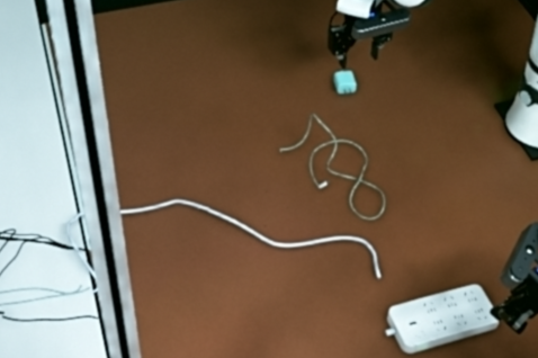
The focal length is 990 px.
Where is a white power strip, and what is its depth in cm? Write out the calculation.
Pixel: (467, 319)
Opposite edges: (386, 334), (491, 304)
Apparent size = sqrt((491 - 386)^2 + (334 - 304)^2) = 109 px
Physical size ≈ 20.4 cm
Depth = focal length * physical size / apparent size = 990 * 20.4 / 109 = 185.3 cm
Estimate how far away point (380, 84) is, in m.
2.267
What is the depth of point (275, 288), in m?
1.849
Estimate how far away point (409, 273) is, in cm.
187.5
